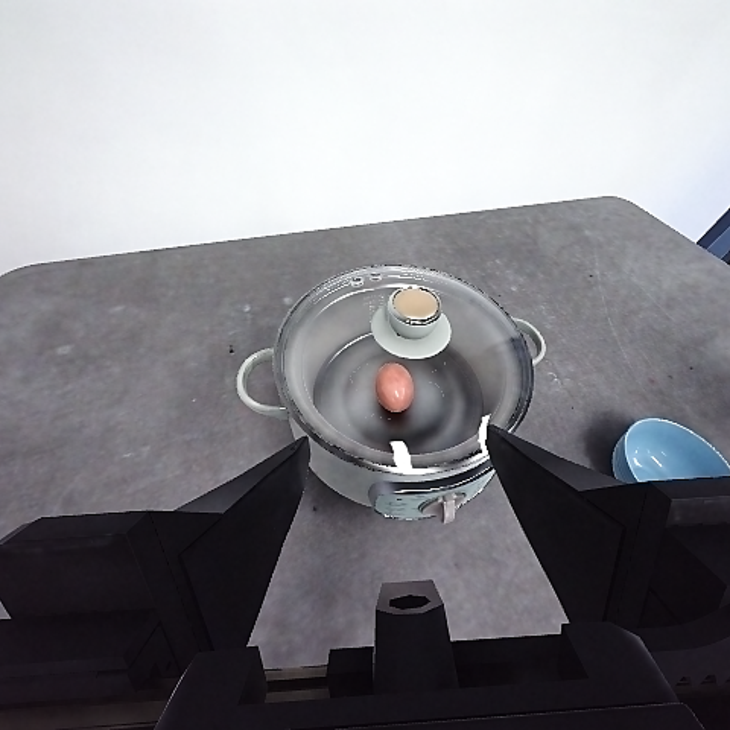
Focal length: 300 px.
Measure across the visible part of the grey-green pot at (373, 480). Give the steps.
True size ≈ 15.6 cm
Edge pixels: (314, 474), (480, 491)
Size in the image = √((480 - 314)² + (491 - 474)²) = 167 px
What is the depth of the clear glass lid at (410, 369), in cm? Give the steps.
True size ≈ 22.6 cm
Edge pixels: (273, 369), (533, 369)
Size in the image = 533 - 273 = 260 px
Distance = focal length × true size / size in the image = 300 × 22.6 / 260 = 26.1 cm
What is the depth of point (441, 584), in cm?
29.2
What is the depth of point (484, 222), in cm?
70.4
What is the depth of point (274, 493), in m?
0.099
